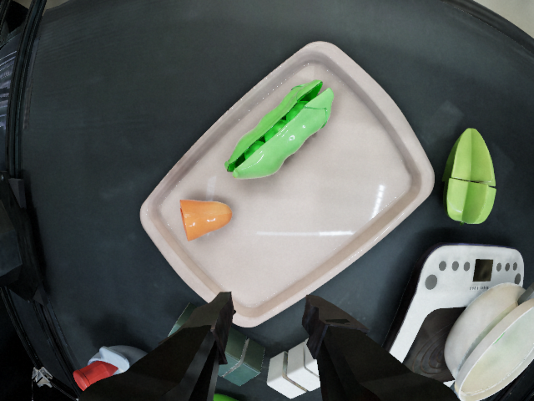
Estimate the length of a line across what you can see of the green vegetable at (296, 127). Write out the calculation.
True span: about 8.4 cm
Opposite edges: (242, 178), (333, 93)
Span in pixels = sqrt((333 - 242)^2 + (178 - 93)^2) = 125 px
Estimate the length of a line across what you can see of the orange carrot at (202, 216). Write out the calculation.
True span: about 3.9 cm
Opposite edges: (181, 221), (231, 211)
Span in pixels = sqrt((231 - 181)^2 + (221 - 211)^2) = 51 px
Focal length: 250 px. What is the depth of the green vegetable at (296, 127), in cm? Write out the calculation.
Distance = focal length * true span / span in pixels = 250 * 8.4 / 125 = 16.8 cm
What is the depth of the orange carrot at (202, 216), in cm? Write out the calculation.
Distance = focal length * true span / span in pixels = 250 * 3.9 / 51 = 19.1 cm
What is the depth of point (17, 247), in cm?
21.7
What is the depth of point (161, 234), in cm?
20.3
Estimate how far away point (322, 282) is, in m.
0.193
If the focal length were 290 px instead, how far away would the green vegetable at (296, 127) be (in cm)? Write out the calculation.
Distance = focal length * true span / span in pixels = 290 * 8.4 / 125 = 19.5 cm
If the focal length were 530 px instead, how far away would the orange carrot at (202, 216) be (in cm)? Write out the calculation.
Distance = focal length * true span / span in pixels = 530 * 3.9 / 51 = 40.5 cm
